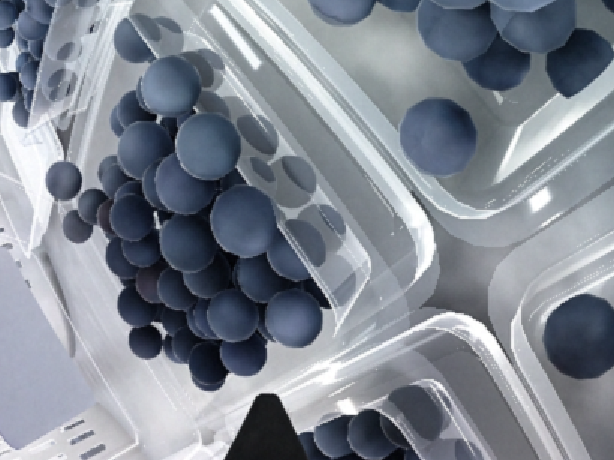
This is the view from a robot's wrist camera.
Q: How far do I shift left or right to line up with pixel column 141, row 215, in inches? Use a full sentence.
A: The side offset from the fingertips to pixel column 141, row 215 works out to 1.3 in to the left.
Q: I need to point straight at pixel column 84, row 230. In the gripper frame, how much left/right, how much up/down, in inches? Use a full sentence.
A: To center pixel column 84, row 230 on the tool axis, the gripper moves 2.7 in to the left and 0.5 in up.
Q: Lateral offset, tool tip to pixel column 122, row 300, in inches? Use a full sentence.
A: The lateral move that lines the hand up with pixel column 122, row 300 is 1.9 in to the left.
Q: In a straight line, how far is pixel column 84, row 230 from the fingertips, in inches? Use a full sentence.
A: Pixel column 84, row 230 sits 4.1 in from the gripper's fingertips.
